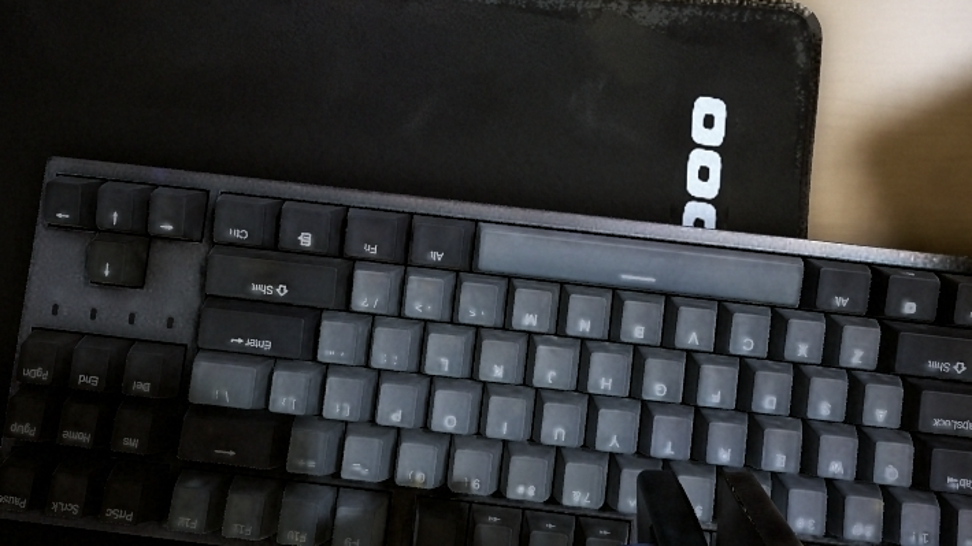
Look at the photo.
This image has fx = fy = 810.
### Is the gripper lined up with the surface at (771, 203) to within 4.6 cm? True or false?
False

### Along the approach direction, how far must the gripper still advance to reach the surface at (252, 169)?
Around 16.2 cm to go.

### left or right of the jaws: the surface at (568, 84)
Going by the photo, left.

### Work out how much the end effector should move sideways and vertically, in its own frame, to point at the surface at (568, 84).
You'd move 1.8 cm left and 9.6 cm up.

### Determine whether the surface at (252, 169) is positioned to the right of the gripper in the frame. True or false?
False

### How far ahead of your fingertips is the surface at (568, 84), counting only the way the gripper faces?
Around 16.1 cm to go.

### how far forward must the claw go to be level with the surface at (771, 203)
Something like 15.4 cm.

